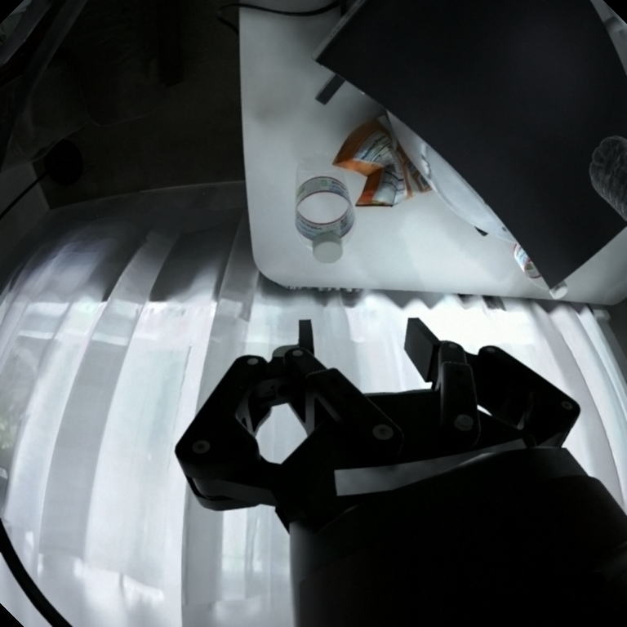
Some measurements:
how far between the clear water bottle located at (326, 194) and the power cord located at (309, 13)
[inches] Answer: 9 inches
Which lies at the greater depth: point (235, 118) or the power cord located at (309, 13)? Answer: point (235, 118)
What's the camera's distance to the clear water bottle located at (326, 194) in inches? Answer: 10 inches
